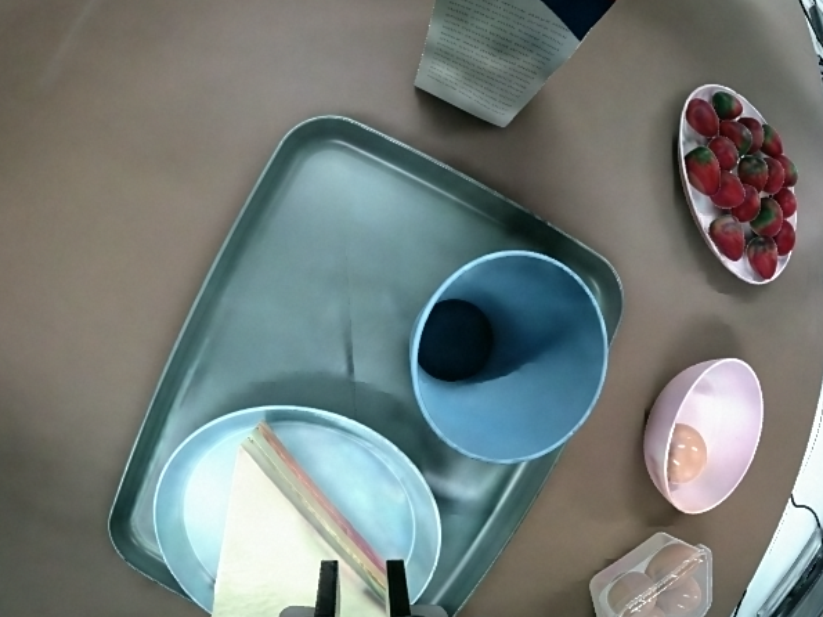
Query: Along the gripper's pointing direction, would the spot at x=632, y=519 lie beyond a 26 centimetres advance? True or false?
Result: false
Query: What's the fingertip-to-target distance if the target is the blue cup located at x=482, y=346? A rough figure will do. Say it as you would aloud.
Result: sixteen centimetres
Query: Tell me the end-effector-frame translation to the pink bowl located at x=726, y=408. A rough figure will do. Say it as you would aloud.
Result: thirty centimetres to the right, two centimetres up and eleven centimetres forward
